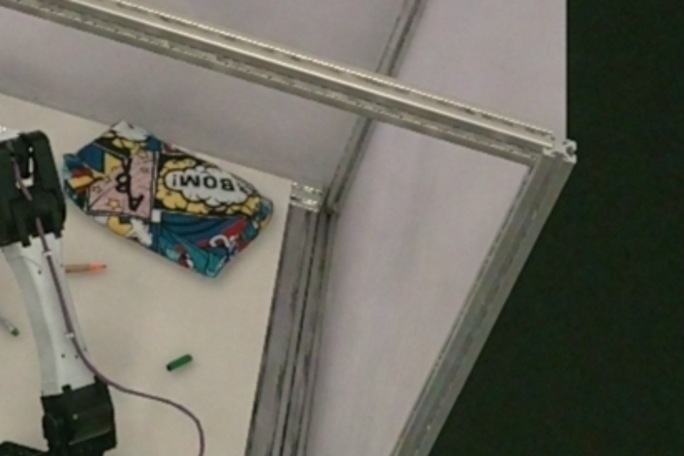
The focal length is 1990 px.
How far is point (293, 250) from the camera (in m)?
3.068
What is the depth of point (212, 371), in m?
2.811
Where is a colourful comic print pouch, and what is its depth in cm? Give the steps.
Pixel: (173, 207)
Endpoints: (74, 153), (250, 241)
Size in pixels = sqrt((250 - 74)**2 + (241 - 153)**2) = 197 px
Physical size ~ 29.7 cm
Depth = focal length * physical size / size in pixels = 1990 * 29.7 / 197 = 300.0 cm
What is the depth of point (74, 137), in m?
3.104
